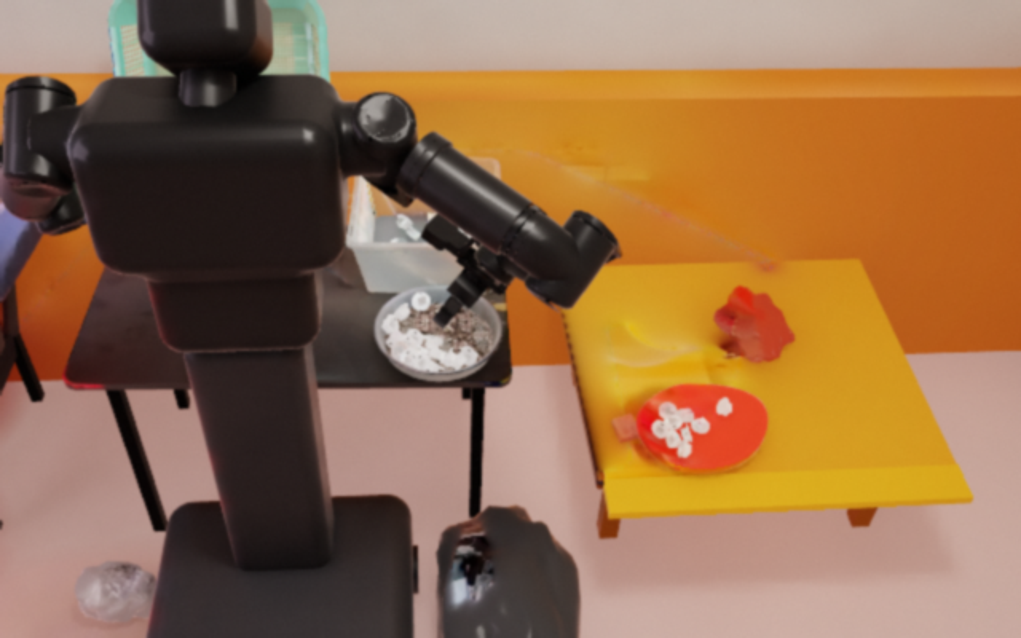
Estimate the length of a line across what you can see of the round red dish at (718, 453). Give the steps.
Actual size ≈ 26.0 cm
Opposite edges: (636, 428), (767, 428)
Size in the image = 767 − 636 = 131 px
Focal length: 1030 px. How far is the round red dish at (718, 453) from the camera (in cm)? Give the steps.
Distance = focal length × actual size / size in the image = 1030 × 26.0 / 131 = 204.4 cm
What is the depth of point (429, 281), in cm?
199.1
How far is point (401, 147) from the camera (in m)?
1.350
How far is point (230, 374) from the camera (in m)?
1.553
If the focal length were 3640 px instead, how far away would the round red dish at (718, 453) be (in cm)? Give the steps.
Distance = focal length × actual size / size in the image = 3640 × 26.0 / 131 = 722.4 cm
